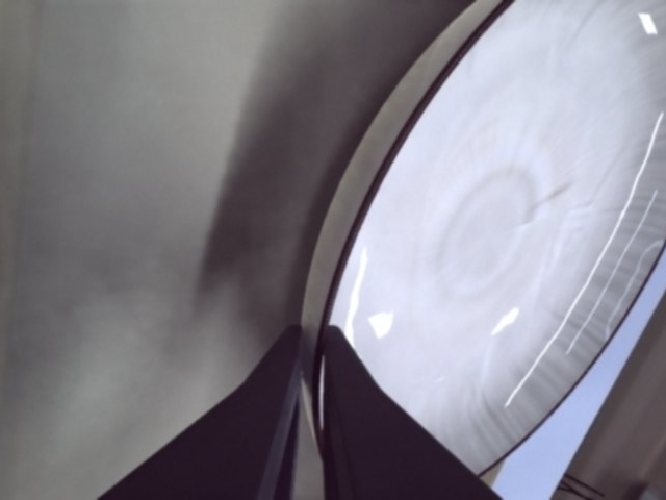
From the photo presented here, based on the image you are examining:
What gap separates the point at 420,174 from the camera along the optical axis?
0.136 metres

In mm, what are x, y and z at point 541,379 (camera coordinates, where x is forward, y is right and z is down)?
(221, 90, 56)

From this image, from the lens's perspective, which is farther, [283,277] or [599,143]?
[599,143]

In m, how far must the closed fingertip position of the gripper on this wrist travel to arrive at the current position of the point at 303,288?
0.030

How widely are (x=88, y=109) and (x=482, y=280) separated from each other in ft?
0.459

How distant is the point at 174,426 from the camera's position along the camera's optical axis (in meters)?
0.134

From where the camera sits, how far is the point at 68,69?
0.084 m

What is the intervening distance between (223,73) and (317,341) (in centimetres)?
5.7

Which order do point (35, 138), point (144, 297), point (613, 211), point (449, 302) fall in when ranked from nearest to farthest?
point (35, 138) → point (144, 297) → point (449, 302) → point (613, 211)

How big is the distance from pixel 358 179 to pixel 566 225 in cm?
13.7

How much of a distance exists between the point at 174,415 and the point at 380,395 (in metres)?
0.077

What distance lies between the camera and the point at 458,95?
129mm

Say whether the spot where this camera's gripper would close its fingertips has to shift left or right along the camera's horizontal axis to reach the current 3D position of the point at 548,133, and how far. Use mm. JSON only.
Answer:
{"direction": "right", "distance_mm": 75}

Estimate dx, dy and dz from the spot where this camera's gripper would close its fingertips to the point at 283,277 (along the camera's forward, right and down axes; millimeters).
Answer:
(20, -9, -15)

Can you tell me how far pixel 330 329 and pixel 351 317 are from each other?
33mm

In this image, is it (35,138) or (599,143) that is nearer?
(35,138)

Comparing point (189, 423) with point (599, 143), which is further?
point (599, 143)

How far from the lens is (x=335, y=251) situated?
0.321 feet

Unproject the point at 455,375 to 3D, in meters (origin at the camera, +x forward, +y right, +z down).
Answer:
(0.196, 0.047, 0.048)

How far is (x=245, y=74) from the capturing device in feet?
0.344

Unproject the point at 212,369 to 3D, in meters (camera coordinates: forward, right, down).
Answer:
(0.134, -0.032, 0.032)

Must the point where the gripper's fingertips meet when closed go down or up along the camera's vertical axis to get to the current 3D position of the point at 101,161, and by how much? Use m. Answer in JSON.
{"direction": "up", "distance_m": 0.038}

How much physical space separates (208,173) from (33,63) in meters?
0.038

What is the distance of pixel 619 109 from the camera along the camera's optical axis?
0.182 m

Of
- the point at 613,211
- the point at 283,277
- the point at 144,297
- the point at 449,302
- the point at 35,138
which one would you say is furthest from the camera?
the point at 613,211

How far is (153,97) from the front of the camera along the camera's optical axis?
0.311ft

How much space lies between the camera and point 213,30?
0.318ft
